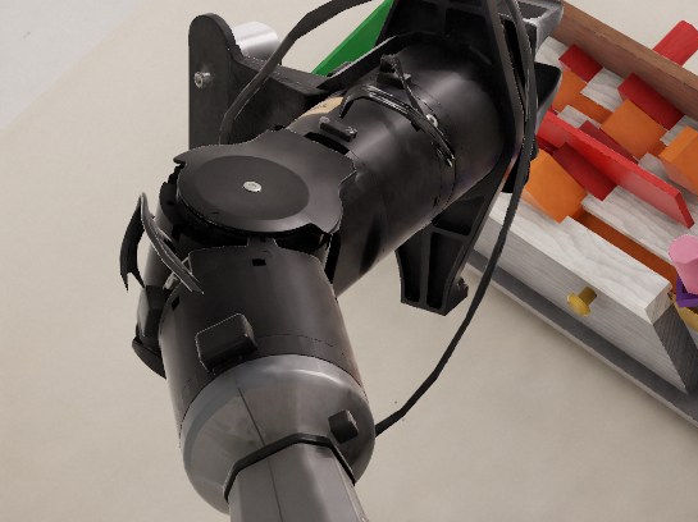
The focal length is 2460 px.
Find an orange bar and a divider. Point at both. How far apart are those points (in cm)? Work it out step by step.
Orange bar: at (692, 160), depth ≈ 113.1 cm
Divider: at (592, 170), depth ≈ 116.0 cm
Offset across the image ≈ 4.4 cm
Depth offset = 116.0 - 113.1 = 2.9 cm
Total distance = sqrt(offset across the image^2 + depth offset^2) = sqrt(4.4^2 + 2.9^2) = 5.3 cm
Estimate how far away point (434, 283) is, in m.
0.937
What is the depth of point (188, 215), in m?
0.764
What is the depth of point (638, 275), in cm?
112.0
